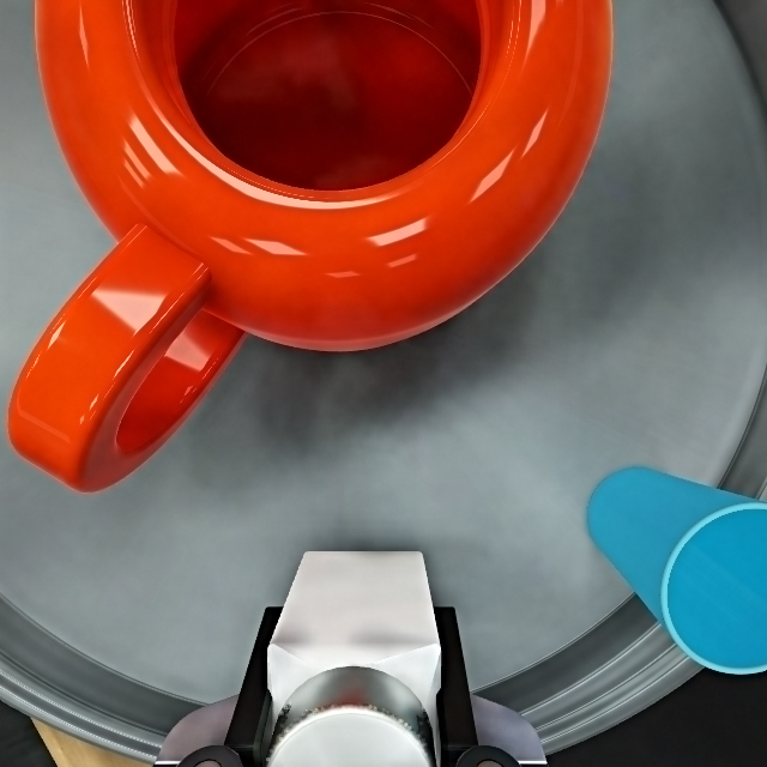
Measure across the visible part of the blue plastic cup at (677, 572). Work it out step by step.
Actual size ≈ 4.4 cm
Opposite edges: (677, 476), (677, 643)
Apparent size = 643 - 476 = 167 px
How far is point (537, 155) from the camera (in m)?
0.081
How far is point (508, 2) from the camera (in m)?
0.077
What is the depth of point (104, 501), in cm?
16.7
